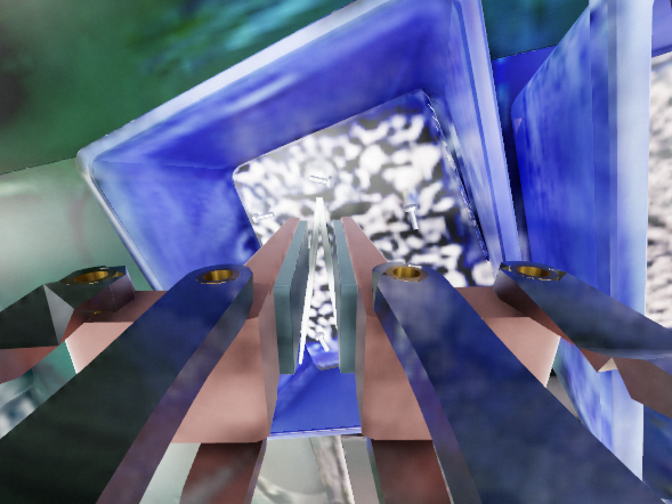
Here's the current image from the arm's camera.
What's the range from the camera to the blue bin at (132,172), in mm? Roughly 106 mm
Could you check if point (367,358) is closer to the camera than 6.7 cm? Yes
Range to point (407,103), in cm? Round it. Roughly 11 cm
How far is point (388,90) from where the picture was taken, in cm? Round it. Roughly 11 cm
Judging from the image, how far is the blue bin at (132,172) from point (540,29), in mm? Roughly 157 mm
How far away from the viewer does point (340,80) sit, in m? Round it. Roughly 0.09 m
